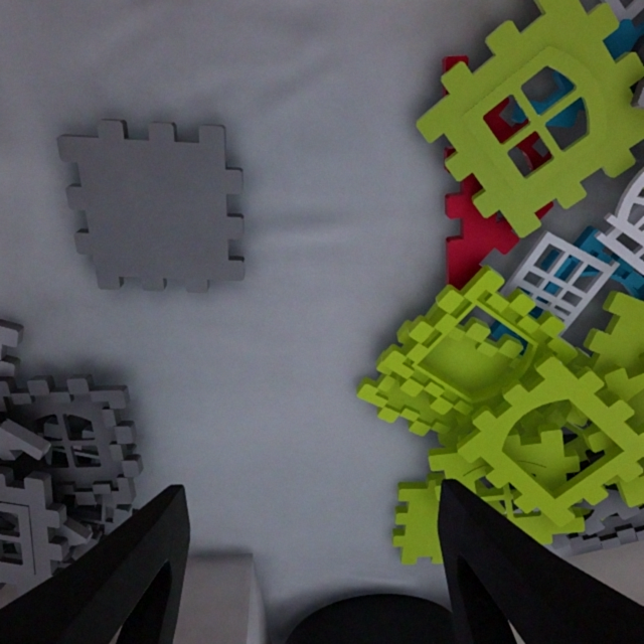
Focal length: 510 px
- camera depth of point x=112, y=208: 0.156 m
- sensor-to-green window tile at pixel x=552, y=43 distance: 0.132 m
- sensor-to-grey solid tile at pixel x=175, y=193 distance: 0.155 m
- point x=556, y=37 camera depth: 0.131 m
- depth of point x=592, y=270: 0.173 m
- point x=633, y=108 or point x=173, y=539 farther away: point x=633, y=108
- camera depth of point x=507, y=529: 0.081 m
